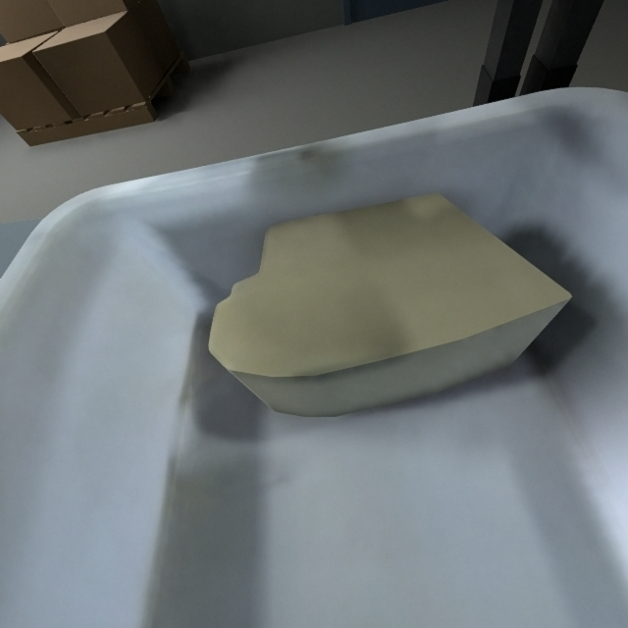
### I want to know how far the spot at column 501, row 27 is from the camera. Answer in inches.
21.0

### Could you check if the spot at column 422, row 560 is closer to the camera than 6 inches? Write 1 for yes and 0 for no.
1

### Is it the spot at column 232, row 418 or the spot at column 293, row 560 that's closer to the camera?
spot at column 293, row 560

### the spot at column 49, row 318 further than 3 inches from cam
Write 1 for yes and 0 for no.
1

